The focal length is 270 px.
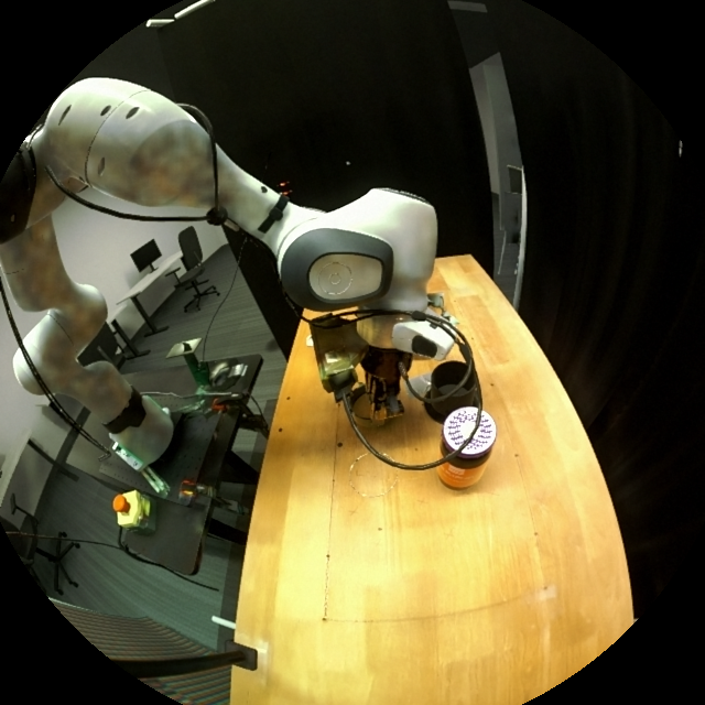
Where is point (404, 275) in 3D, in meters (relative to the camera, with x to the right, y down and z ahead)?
(0.054, -0.079, 0.267)

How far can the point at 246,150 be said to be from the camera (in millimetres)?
668

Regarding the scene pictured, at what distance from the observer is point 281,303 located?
1.08m

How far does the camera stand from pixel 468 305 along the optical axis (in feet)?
2.17

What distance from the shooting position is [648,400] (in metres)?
0.35

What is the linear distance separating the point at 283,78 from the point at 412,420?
1.03m

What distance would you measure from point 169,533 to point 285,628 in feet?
1.04

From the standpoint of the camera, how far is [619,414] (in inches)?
19.10

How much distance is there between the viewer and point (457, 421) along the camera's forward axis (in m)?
0.30

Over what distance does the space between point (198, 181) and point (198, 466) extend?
53.0 centimetres

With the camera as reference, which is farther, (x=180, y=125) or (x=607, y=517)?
(x=607, y=517)

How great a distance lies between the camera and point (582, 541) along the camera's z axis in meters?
0.22

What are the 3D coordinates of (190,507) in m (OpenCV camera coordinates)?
(-0.330, 0.315, 0.415)

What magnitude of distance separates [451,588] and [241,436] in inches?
63.51

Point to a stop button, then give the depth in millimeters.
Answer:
(139,519), 355 millimeters

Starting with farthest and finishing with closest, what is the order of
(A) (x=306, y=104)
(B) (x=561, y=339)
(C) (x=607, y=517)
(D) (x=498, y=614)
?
(B) (x=561, y=339), (A) (x=306, y=104), (C) (x=607, y=517), (D) (x=498, y=614)

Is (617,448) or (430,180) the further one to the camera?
(430,180)

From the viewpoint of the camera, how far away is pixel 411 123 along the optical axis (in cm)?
62.3
